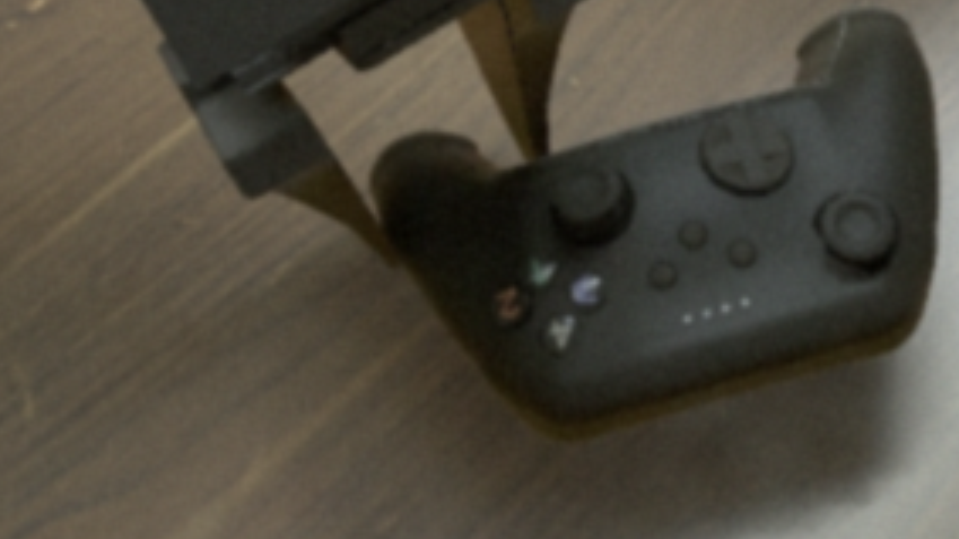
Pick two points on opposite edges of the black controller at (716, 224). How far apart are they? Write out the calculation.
Real size ≈ 13.8 cm
Edges: (427, 308), (938, 160)
Size in the image = √((938 - 427)² + (308 - 160)²) = 532 px
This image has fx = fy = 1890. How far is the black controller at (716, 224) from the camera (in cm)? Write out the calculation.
Depth = focal length · real size / size in the image = 1890 · 13.8 / 532 = 49.0 cm
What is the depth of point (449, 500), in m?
0.54
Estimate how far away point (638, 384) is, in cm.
46.7
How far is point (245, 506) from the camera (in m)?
0.55
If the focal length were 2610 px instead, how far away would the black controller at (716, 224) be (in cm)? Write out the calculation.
Depth = focal length · real size / size in the image = 2610 · 13.8 / 532 = 67.7 cm
